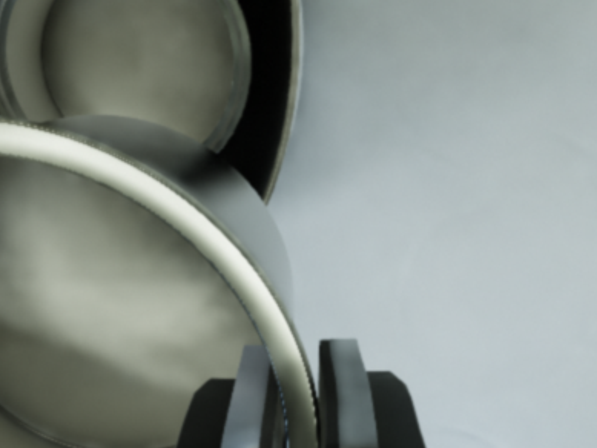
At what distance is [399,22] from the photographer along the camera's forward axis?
28.1 centimetres

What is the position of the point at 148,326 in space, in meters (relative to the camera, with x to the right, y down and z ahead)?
(-0.037, 0.025, 0.164)

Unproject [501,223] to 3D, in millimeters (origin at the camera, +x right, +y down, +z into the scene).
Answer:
(92, 0, 300)

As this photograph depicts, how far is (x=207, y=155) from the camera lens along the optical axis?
14.5 cm

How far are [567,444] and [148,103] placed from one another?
257mm

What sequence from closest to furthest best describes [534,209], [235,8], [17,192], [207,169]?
[207,169], [17,192], [235,8], [534,209]

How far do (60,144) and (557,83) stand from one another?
9.77 inches

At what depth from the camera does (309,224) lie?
0.302 m

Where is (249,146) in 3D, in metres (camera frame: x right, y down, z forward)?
(-0.021, -0.033, 0.285)

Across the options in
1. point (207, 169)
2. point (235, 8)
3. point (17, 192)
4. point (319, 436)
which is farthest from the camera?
point (235, 8)

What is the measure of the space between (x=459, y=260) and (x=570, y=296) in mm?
55

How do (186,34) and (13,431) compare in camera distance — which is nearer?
(13,431)

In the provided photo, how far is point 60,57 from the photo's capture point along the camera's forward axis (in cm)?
28.3

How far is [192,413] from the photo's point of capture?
0.099 meters

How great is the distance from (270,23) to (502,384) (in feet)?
0.652

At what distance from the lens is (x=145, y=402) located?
0.169m

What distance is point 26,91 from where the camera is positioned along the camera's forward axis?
26.5cm

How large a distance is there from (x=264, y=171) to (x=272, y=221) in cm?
11.6

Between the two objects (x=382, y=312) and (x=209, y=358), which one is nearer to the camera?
(x=209, y=358)

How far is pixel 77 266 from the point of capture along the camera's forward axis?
160 millimetres

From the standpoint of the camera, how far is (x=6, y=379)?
0.168 m

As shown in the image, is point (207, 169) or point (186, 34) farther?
point (186, 34)
